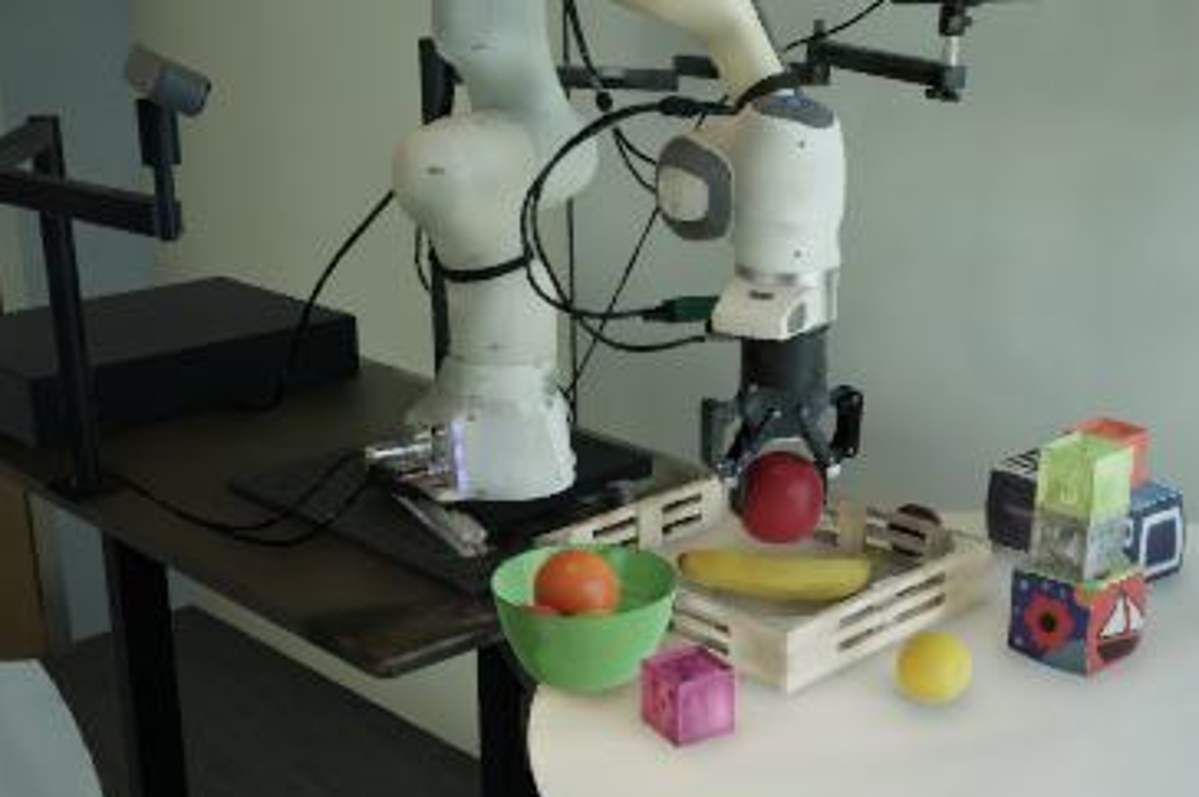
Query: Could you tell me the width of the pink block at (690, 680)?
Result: 0.07 m.
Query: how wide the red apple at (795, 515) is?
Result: 0.07 m.
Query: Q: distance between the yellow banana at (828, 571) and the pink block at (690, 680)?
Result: 0.28 m.
